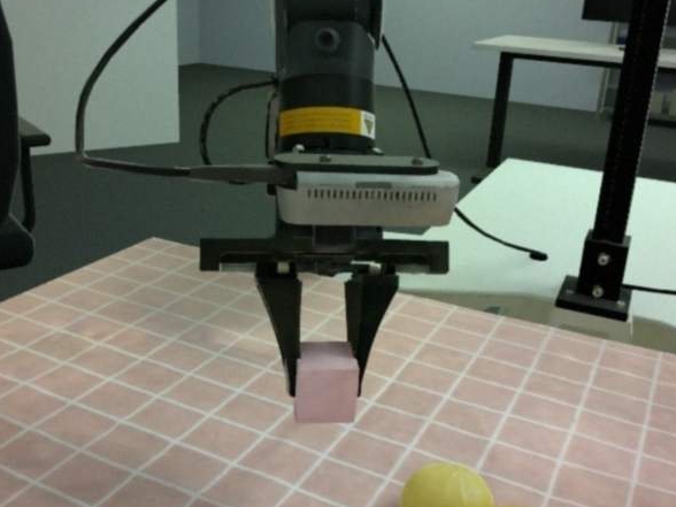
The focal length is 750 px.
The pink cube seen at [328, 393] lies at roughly 413 mm from the camera.
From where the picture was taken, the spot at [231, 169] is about 350 mm away.
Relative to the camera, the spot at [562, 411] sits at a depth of 579 mm.
